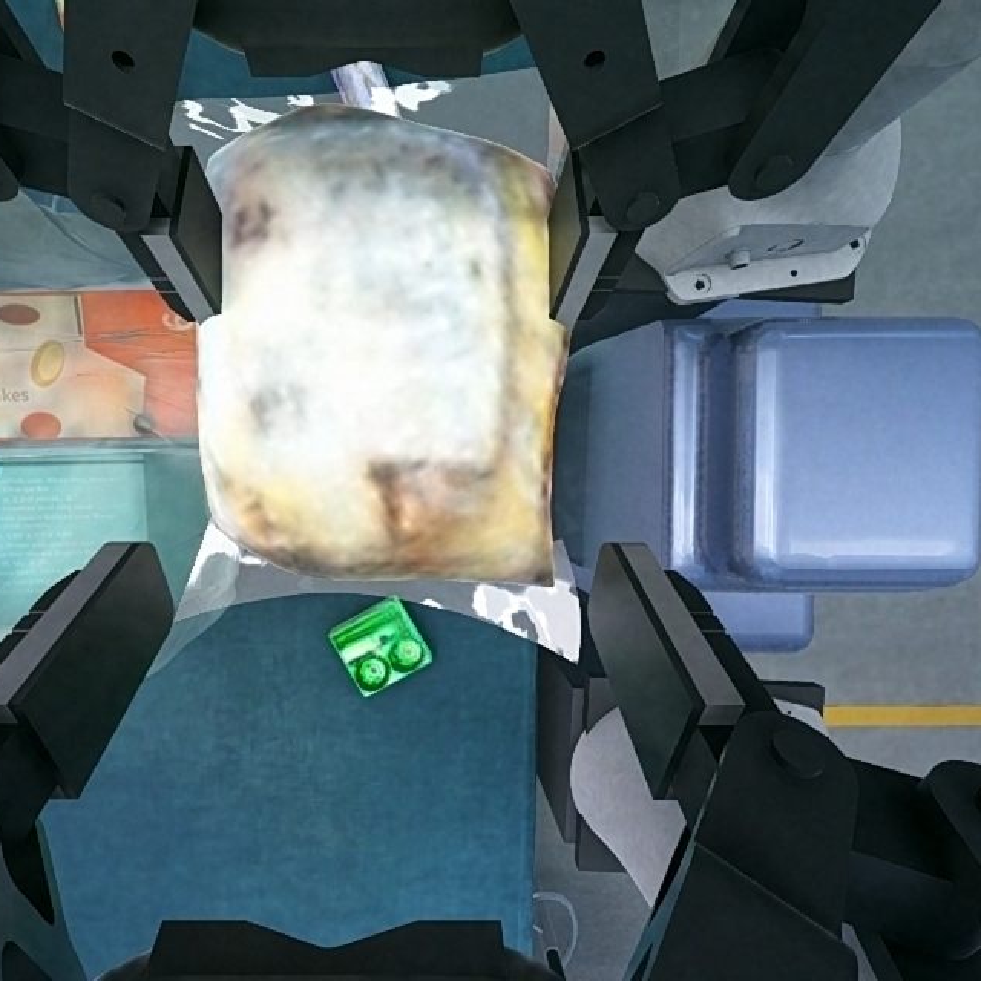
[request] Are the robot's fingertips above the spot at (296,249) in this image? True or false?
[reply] false
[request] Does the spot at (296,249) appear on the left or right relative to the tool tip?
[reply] left
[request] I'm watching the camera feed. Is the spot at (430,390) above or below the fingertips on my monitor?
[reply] above
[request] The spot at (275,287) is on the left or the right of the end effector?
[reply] left
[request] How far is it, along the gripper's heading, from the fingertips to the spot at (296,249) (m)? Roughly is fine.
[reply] about 0.04 m
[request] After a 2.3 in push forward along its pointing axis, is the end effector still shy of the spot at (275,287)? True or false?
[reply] false
